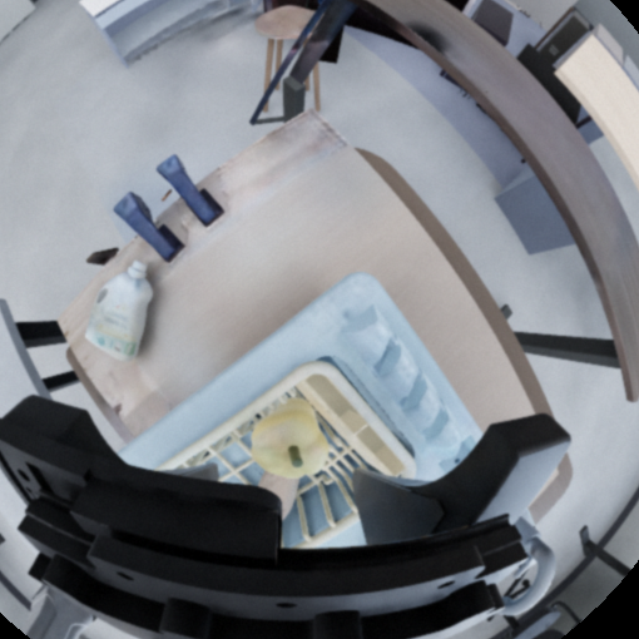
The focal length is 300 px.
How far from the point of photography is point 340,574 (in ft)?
0.082

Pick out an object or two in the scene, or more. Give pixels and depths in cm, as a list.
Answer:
- yellow dish rack [336,401]: 23.3 cm
- blue clamp [194,198]: 23.3 cm
- yellow bell pepper [288,434]: 17.4 cm
- white detergent bottle [115,303]: 23.2 cm

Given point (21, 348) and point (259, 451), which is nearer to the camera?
point (259, 451)

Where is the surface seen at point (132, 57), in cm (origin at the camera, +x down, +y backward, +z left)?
(-123.7, -80.5, 86.8)

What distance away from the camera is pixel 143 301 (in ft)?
0.793

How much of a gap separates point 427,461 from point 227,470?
0.176 meters

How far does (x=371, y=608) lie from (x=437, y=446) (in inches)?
7.86

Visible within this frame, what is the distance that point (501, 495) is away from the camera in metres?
0.048

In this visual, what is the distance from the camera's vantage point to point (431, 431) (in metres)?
0.201

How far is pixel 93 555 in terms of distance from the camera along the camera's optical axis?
0.020 metres

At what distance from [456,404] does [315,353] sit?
0.118 m

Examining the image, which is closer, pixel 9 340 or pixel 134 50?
pixel 9 340

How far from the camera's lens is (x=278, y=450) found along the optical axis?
17.4cm

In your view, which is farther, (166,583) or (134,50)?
(134,50)

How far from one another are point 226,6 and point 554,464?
1899 mm

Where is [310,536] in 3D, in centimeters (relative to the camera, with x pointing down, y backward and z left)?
(17.7, -19.8, 0.4)

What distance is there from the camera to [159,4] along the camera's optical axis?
0.734m

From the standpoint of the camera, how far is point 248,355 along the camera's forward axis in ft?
0.634
